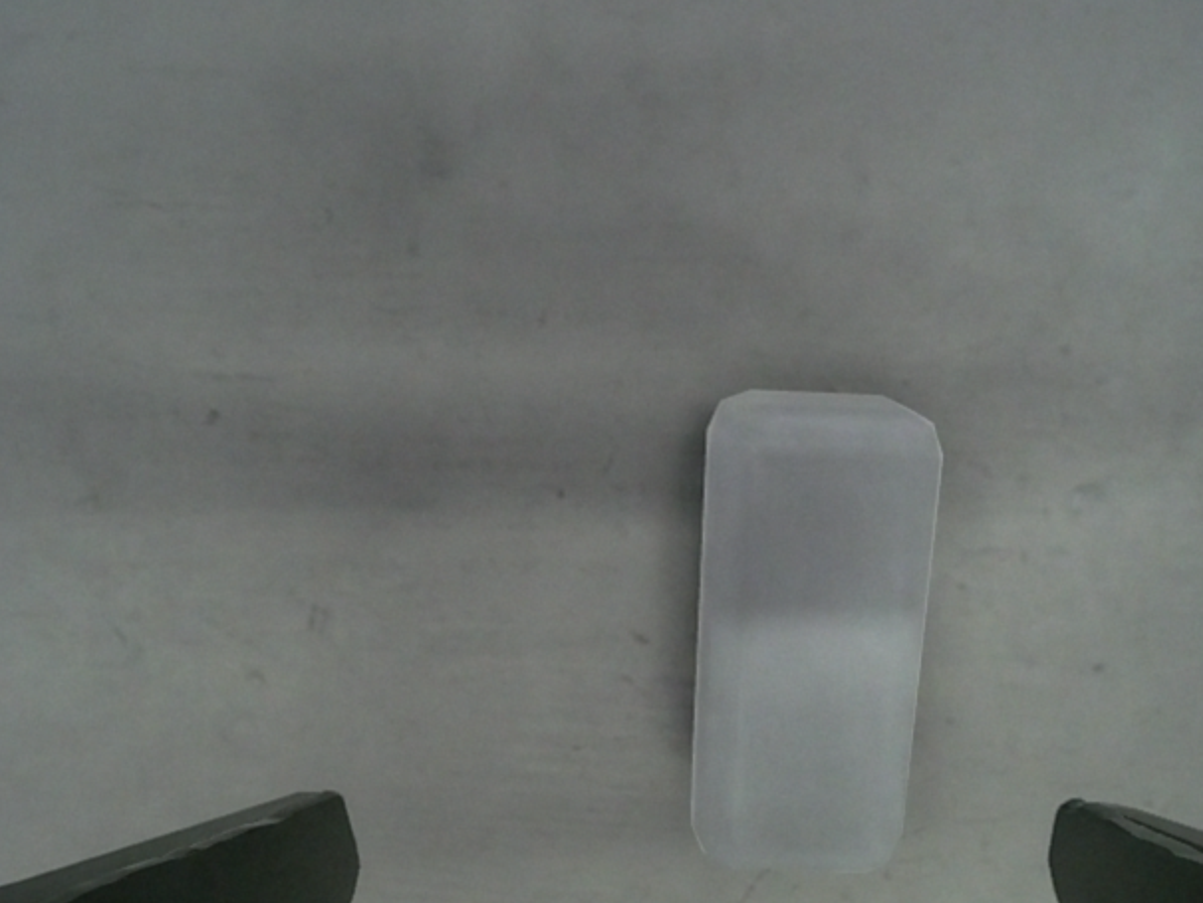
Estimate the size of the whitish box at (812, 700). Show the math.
Actual size ≈ 8.6 cm
Edge pixels: (805, 871), (827, 393)
Size in the image = √((827 - 805)² + (871 - 393)²) = 479 px
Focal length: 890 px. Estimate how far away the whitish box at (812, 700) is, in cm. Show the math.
Depth = focal length · actual size / size in the image = 890 · 8.6 / 479 = 16.0 cm
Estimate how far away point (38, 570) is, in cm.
18.2
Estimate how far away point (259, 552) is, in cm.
18.2
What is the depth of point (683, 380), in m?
0.173
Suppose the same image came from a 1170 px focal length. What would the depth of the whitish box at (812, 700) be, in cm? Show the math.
Depth = focal length · actual size / size in the image = 1170 · 8.6 / 479 = 21.0 cm
